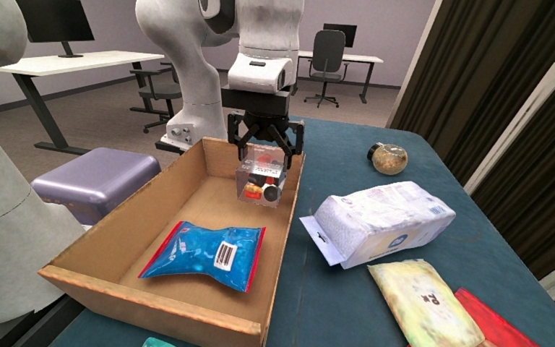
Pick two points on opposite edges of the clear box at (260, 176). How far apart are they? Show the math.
Actual size ≈ 13.2 cm
Endpoints: (254, 203), (267, 145)
Apparent size = sqrt((267 - 254)^2 + (203 - 145)^2) = 59 px
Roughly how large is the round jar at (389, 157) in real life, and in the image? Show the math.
Actual size ≈ 9.0 cm
Endpoints: (385, 173), (394, 145)
Apparent size = sqrt((394 - 385)^2 + (173 - 145)^2) = 29 px
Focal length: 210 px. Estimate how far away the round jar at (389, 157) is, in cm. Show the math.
Depth = focal length * actual size / apparent size = 210 * 9.0 / 29 = 65.2 cm
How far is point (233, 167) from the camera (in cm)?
54.5
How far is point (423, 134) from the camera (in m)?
1.093
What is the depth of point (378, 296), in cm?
33.9
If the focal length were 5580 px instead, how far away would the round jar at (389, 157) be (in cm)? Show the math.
Depth = focal length * actual size / apparent size = 5580 * 9.0 / 29 = 1731.7 cm
